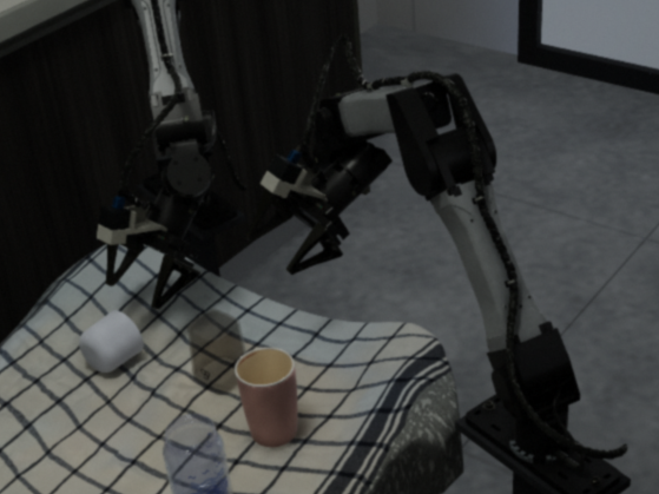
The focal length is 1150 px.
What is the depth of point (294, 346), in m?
1.603
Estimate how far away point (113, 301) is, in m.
1.709
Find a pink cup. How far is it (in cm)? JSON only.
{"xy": [268, 425], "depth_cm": 141.6}
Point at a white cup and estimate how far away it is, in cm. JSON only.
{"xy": [112, 350], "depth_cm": 155.4}
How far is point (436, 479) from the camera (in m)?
1.495
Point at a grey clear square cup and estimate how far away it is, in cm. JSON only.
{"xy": [213, 361], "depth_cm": 150.3}
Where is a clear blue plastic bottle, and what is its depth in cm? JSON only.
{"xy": [193, 479], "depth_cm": 130.2}
